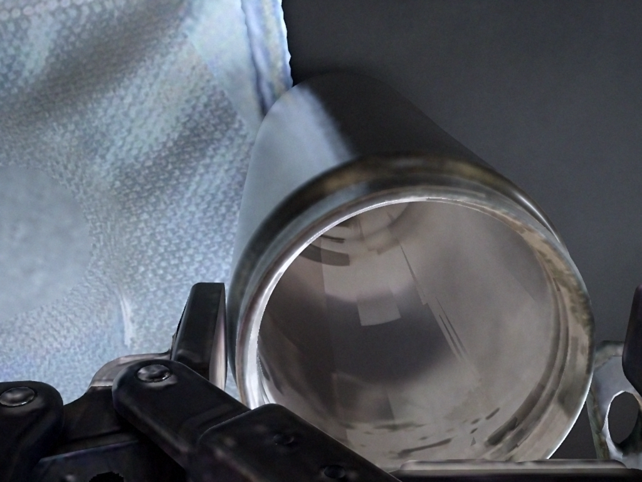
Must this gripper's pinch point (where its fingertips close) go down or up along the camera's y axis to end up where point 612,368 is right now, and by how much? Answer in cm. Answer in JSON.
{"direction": "down", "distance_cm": 3.5}

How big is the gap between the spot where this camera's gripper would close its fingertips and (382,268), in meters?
0.143

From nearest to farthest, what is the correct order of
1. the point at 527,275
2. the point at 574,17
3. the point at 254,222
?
1. the point at 254,222
2. the point at 527,275
3. the point at 574,17

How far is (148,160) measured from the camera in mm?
350

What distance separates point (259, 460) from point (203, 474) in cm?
1.1

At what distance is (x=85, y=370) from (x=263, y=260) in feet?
0.868

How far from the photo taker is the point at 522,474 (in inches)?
3.67

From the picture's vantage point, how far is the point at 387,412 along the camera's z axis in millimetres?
208

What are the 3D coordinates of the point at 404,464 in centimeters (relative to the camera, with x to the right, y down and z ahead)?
(1.1, 2.9, 9.7)

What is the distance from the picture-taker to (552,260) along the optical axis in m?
0.151

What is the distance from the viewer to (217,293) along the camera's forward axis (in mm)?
145

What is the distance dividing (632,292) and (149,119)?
0.829ft

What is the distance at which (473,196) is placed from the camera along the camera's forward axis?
0.143m

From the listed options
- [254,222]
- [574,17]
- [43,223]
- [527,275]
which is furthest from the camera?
[43,223]

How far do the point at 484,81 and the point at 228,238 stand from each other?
5.60 inches

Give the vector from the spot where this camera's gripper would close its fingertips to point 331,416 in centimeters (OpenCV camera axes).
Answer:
(-2.0, 3.4, 3.0)

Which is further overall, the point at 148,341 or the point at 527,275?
the point at 148,341

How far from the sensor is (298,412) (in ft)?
0.625

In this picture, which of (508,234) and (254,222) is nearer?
(254,222)

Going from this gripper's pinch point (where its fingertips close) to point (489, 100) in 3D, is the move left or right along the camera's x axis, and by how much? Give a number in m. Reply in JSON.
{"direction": "right", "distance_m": 0.057}

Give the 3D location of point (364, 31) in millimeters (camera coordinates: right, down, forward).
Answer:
(20, -95, 338)

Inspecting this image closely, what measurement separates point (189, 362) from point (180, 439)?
25 mm

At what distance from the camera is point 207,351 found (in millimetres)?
122

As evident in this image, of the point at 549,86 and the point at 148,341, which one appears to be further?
the point at 148,341

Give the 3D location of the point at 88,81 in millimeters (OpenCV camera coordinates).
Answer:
(-106, -72, 338)

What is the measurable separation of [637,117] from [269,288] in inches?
10.39

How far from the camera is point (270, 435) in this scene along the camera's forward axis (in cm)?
8.8
